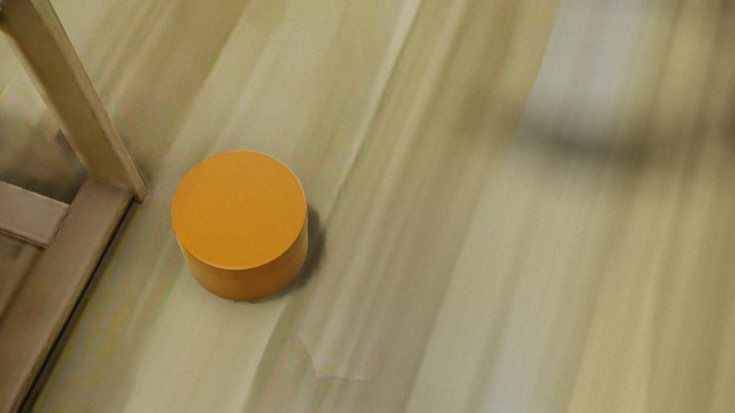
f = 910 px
Measured in 3D, the distance from the orange round container at (x=296, y=262) to pixel (x=32, y=61) is 12cm.
The 3D distance between pixel (x=293, y=208) and pixel (x=63, y=217) comes to 10cm.
By my estimate, the orange round container at (x=296, y=262) is 36cm from the camera.
The estimated depth of pixel (x=293, y=208) from the camera is 35cm.
Of pixel (x=32, y=61) and pixel (x=63, y=217), the one farther from the camera is pixel (x=63, y=217).
From the viewpoint of this photo, pixel (x=2, y=267) is 36cm away.
Pixel (x=140, y=200) and pixel (x=301, y=257) are 8cm apart.
